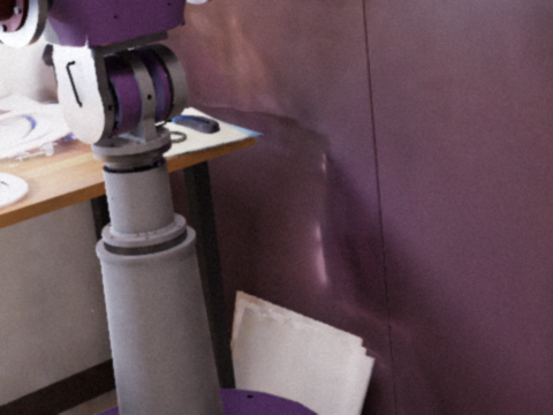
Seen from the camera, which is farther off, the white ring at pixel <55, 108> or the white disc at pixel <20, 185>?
the white ring
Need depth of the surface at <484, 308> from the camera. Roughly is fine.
7 feet
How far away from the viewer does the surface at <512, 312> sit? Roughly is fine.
7 feet
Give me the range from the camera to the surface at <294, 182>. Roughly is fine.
8 feet
